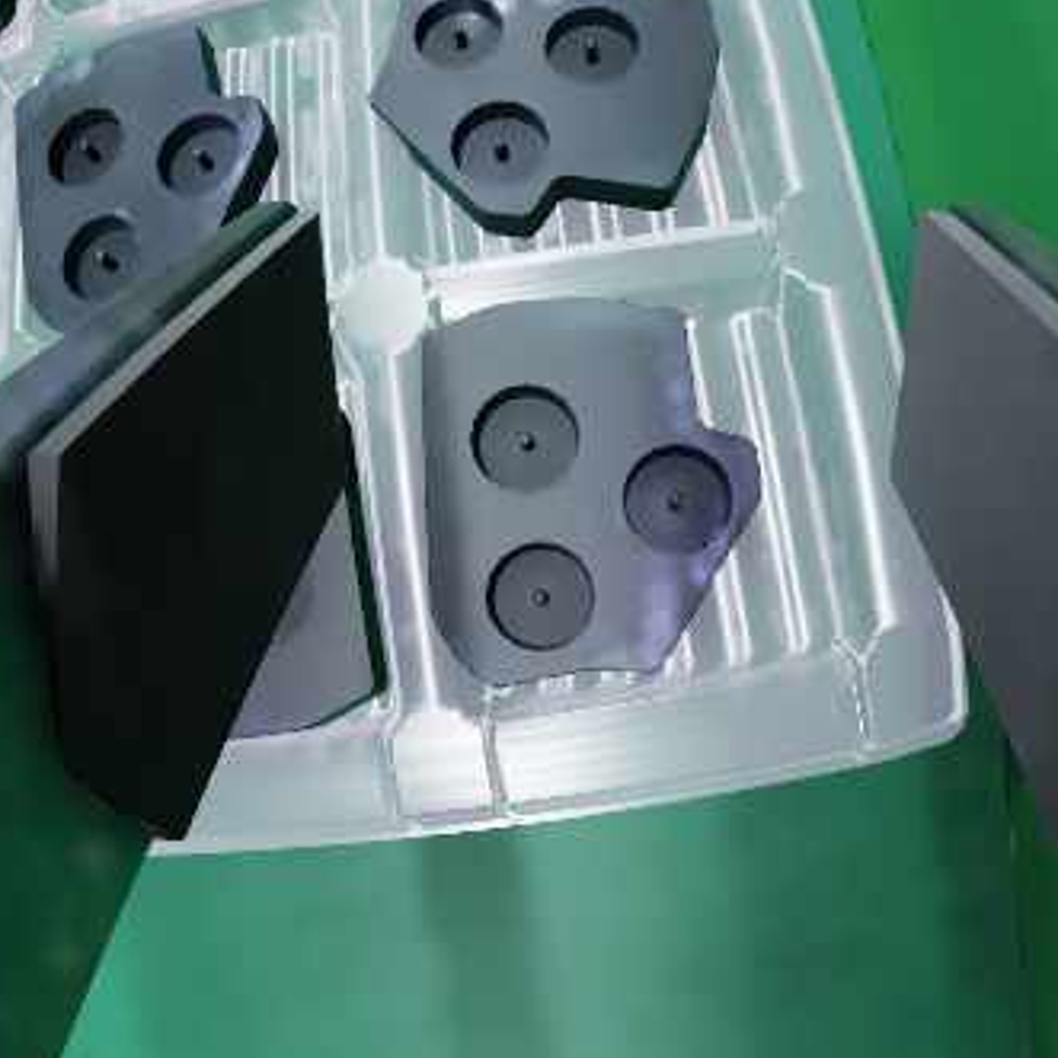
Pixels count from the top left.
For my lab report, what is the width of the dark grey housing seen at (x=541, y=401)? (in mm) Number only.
41
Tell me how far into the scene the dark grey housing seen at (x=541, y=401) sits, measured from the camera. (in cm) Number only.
12.9
